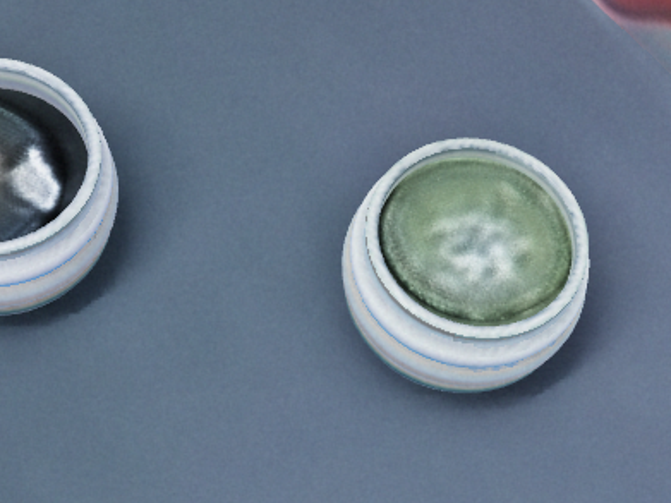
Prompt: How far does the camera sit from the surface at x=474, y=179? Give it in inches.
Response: The depth is 16.5 inches.

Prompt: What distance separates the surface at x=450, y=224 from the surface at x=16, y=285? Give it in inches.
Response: 4.4 inches

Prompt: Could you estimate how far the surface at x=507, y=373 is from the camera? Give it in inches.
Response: I'd estimate 16.0 inches.

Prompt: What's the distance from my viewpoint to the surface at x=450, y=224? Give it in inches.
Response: Roughly 16.2 inches.

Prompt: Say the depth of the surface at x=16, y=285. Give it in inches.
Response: It's roughly 15.8 inches from the lens.

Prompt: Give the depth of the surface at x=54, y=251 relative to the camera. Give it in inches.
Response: About 15.7 inches.

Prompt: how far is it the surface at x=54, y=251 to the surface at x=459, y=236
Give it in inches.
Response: It's about 4.0 inches.

